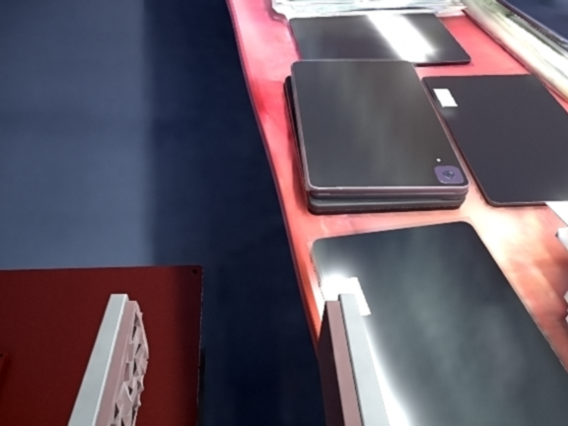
How far are the spot at pixel (265,299) and the spot at pixel (194,423) from each other? In cm, please. No need to be exact. Answer in JSON.
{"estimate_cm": 52}
how much behind the spot at pixel (122,300) is the spot at pixel (265,299)
In cm, please. No need to be exact. Answer in JSON.
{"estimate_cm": 119}
The spot at pixel (143,133) is how far from the camera? In cm, please. No need to be exact. Answer in JSON.
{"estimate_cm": 176}
Tell me the distance from the viewpoint to the spot at pixel (283,369). In cm, please. No need to be exact. Answer in JSON.
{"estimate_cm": 115}
State how much farther from the camera the spot at pixel (250,232) is than the spot at pixel (194,423). In cm, please. No need to be exact. Answer in JSON.
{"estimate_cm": 66}
Estimate the camera's range to the spot at pixel (286,400). In cm, please. No need to be exact. Answer in JSON.
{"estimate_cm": 110}
